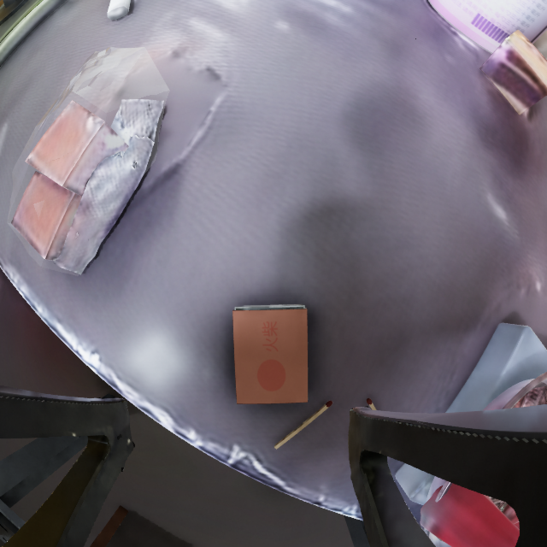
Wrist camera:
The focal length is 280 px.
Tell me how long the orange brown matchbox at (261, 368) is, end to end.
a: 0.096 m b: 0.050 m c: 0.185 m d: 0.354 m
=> b
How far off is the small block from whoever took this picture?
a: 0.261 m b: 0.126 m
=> b
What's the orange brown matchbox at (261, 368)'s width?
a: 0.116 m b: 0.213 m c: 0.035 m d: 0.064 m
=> c
